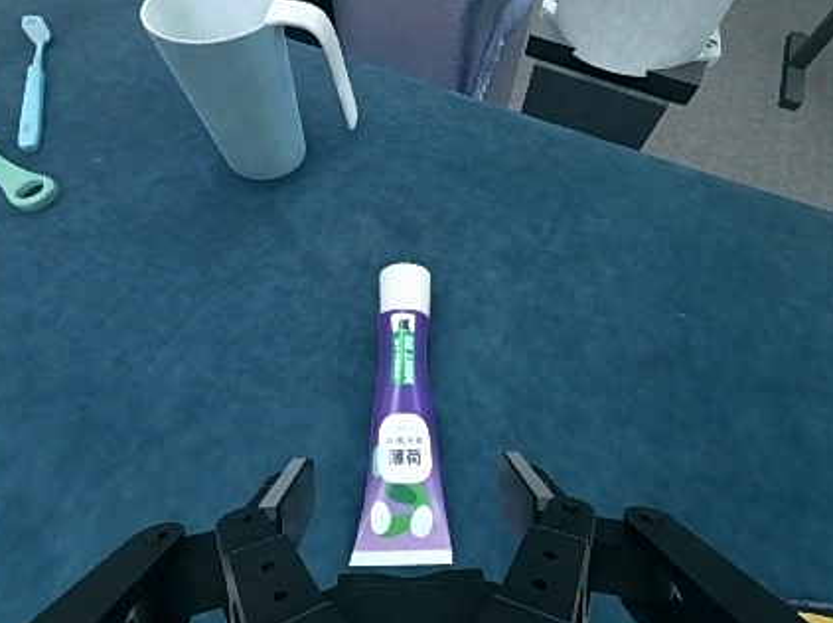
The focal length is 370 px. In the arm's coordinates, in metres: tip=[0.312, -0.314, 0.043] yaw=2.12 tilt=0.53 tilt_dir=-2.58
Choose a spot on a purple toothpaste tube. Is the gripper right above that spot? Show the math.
Purple toothpaste tube: pixel (401, 468)
Going straight down, the gripper lands at: (407, 485)
Offset right in the picture ≈ -0.002 m
Offset up in the picture ≈ 0.008 m
Picture right, in the arm's axes = (cos(yaw), sin(yaw)) = (cos(2.12), sin(2.12)) = (-0.522, 0.853)
Picture up, in the arm's axes = (-sin(yaw), cos(yaw)) = (-0.853, -0.522)
Move = offset right × picture right + offset up × picture up = -0.002 × (-0.522, 0.853) + 0.008 × (-0.853, -0.522) = (-0.006, -0.006) m
New position = tip + move = (0.312, -0.314) + (-0.006, -0.006) = (0.306, -0.320) m
Length of the move = √((-0.006)² + (-0.006)²) = 0.008 m
Lined up (within 0.02 m)? 0.008 < 0.02, so yes
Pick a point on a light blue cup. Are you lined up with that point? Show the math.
Light blue cup: pixel (231, 26)
Going straight down, the gripper lands at: (407, 485)
Offset right in the picture ≈ -0.120 m
Offset up in the picture ≈ 0.307 m
Picture right, in the arm's axes = (cos(yaw), sin(yaw)) = (cos(2.12), sin(2.12)) = (-0.522, 0.853)
Picture up, in the arm's axes = (-sin(yaw), cos(yaw)) = (-0.853, -0.522)
Move = offset right × picture right + offset up × picture up = -0.120 × (-0.522, 0.853) + 0.307 × (-0.853, -0.522) = (-0.199, -0.263) m
New position = tip + move = (0.312, -0.314) + (-0.199, -0.263) = (0.113, -0.577) m
Length of the move = √((-0.199)² + (-0.263)²) = 0.330 m
Lined up (within 0.02 m)? 0.330 ≥ 0.02, so no
